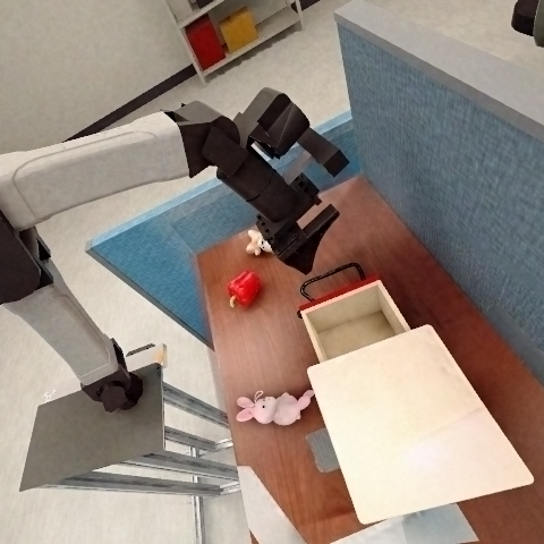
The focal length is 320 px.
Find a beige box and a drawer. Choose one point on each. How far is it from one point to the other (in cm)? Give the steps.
Beige box: pixel (434, 459), depth ≈ 30.2 cm
Drawer: pixel (372, 304), depth ≈ 47.6 cm
Offset in the image plane ≈ 12.8 cm
Depth offset = 47.6 − 30.2 = 17.4 cm
Total distance = √(offset in the image plane² + depth offset²) = √(12.8² + 17.4²) = 21.6 cm
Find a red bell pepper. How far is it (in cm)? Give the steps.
Location: (246, 282)
Opposite edges: (230, 300), (259, 277)
Size in pixels = √((259 − 230)² + (300 − 277)²) = 37 px
True size ≈ 6.9 cm
Depth = focal length × true size ÷ size in pixels = 320 × 6.9 ÷ 37 = 59.7 cm
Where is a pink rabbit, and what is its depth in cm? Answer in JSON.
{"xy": [265, 408], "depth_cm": 46.8}
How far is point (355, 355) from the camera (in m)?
0.382
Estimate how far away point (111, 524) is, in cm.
124.7
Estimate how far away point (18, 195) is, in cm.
29.2
